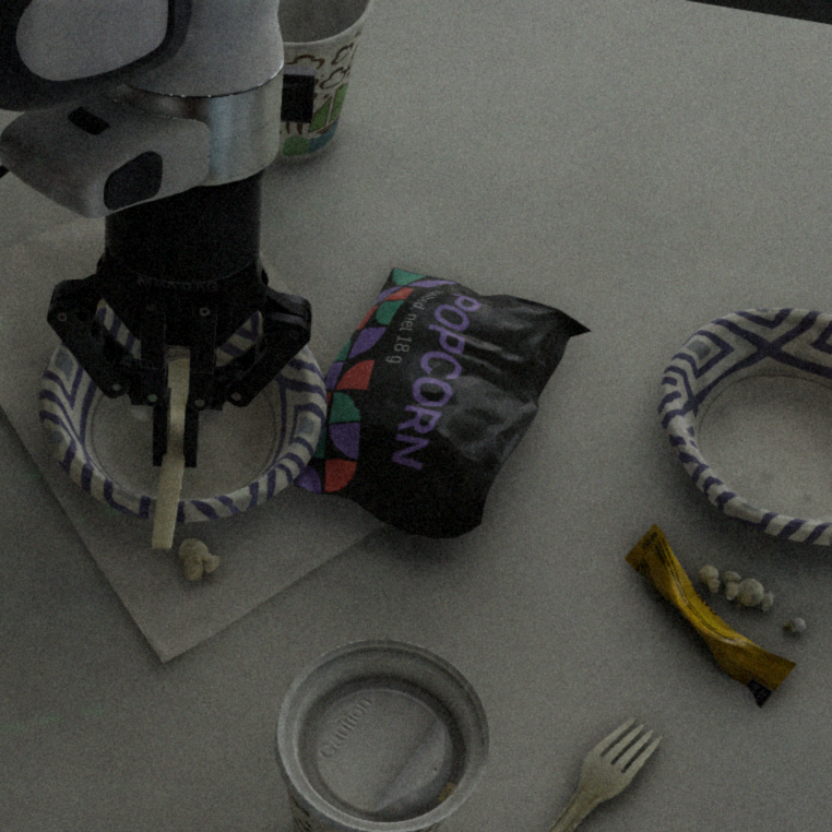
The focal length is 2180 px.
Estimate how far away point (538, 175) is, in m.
1.30
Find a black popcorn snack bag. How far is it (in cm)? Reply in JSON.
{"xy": [480, 366], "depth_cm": 116.1}
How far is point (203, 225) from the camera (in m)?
1.01
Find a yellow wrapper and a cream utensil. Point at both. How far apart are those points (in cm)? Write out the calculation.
Yellow wrapper: pixel (739, 652), depth ≈ 110.2 cm
Cream utensil: pixel (593, 782), depth ≈ 106.1 cm
Offset in the image plane ≈ 9.9 cm
Depth offset = 110.2 - 106.1 = 4.1 cm
Total distance = sqrt(offset in the image plane^2 + depth offset^2) = sqrt(9.9^2 + 4.1^2) = 10.7 cm
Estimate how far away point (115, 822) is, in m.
1.05
